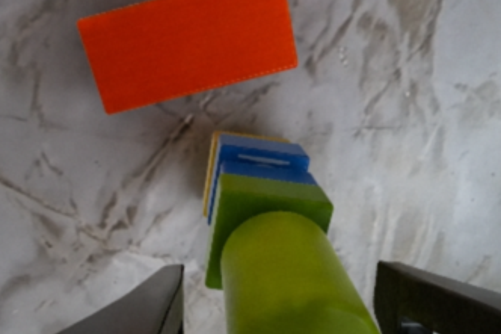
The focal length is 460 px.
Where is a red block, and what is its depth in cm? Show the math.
Pixel: (202, 56)
Opposite edges: (91, 69), (289, 15)
Size in pixels = sqrt((289 - 91)^2 + (69 - 15)^2) = 205 px
True size ≈ 5.7 cm
Depth = focal length * true size / size in pixels = 460 * 5.7 / 205 = 12.8 cm
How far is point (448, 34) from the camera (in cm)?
15.7
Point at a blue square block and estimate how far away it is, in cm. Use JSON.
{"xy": [266, 150], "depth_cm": 14.0}
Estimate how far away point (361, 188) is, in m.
0.176
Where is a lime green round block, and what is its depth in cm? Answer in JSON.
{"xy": [319, 318], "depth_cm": 8.0}
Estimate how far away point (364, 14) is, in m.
0.155
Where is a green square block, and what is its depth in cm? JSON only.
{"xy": [305, 198], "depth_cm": 11.5}
